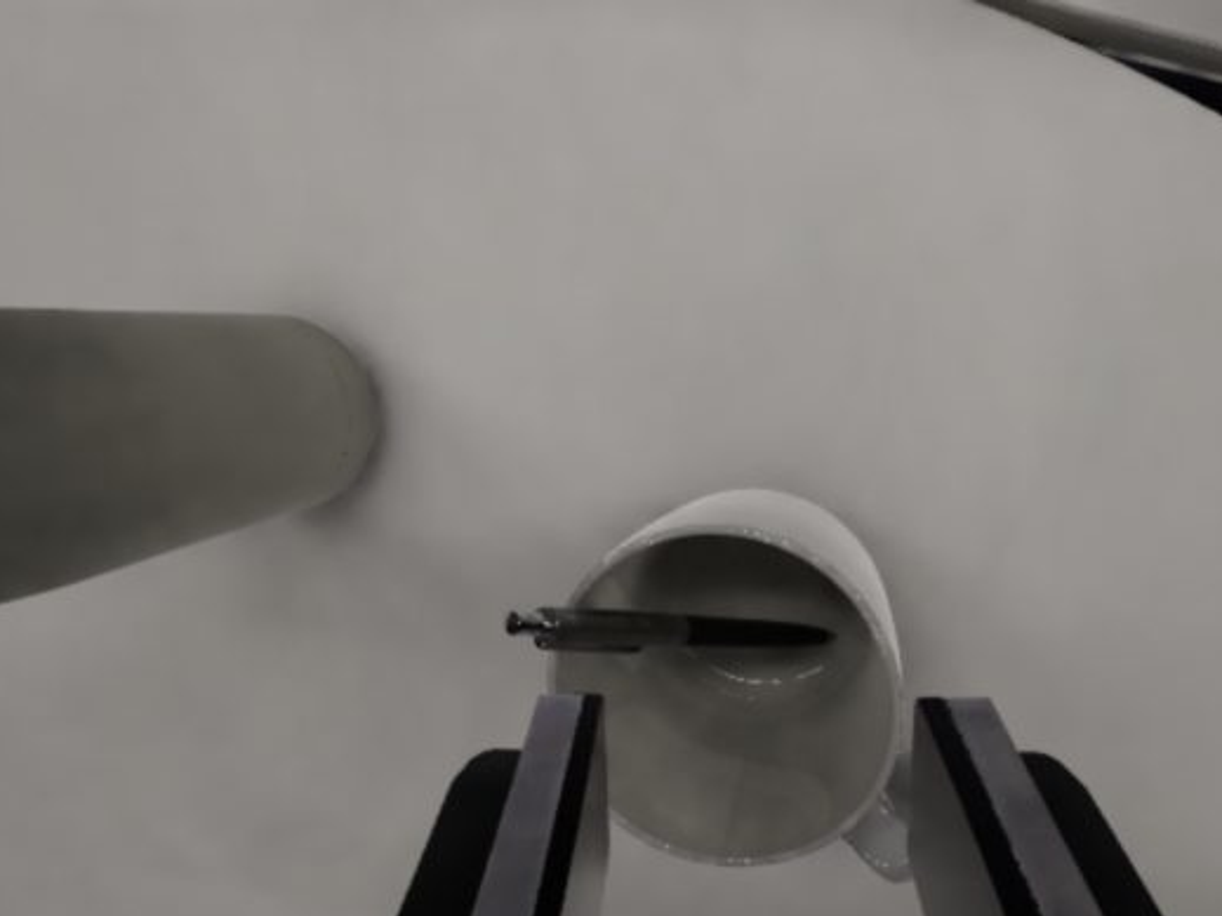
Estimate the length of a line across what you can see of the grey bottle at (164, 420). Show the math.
Real size ≈ 6.8 cm
Opposite edges: (164, 310), (164, 553)
Size in pixels = 553 − 310 = 243 px
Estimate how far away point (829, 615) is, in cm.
33.3
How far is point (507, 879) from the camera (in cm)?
7.6
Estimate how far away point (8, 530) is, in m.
0.21
